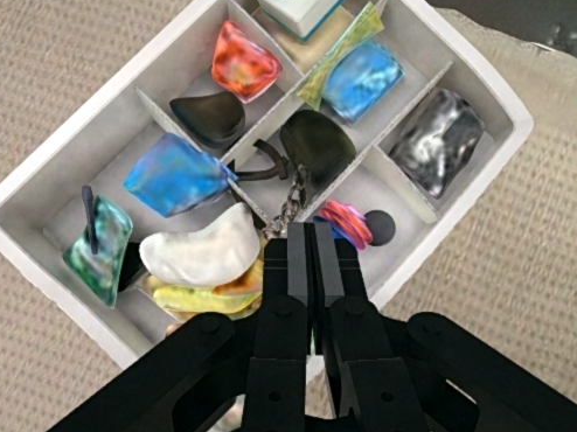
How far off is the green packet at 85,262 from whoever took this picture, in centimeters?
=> About 24.7 centimeters.
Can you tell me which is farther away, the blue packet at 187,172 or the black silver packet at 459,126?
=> The black silver packet.
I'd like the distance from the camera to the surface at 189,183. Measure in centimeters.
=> About 24.7 centimeters.
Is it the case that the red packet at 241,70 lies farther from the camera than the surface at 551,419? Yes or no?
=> Yes.
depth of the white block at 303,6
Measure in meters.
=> About 0.249 meters.
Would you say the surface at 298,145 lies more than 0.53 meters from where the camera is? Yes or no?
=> No.
